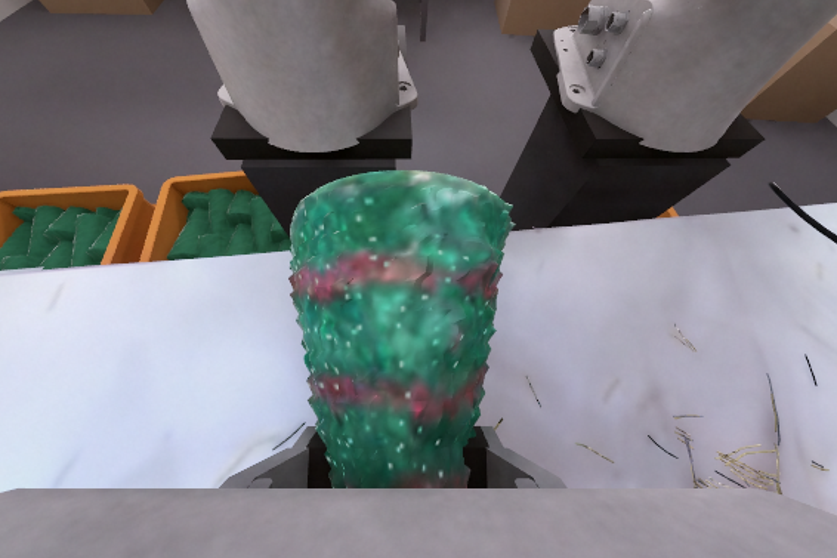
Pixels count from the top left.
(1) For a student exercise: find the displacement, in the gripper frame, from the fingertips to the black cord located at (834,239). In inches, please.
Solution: right 10.6, then up 3.6, then forward 1.9
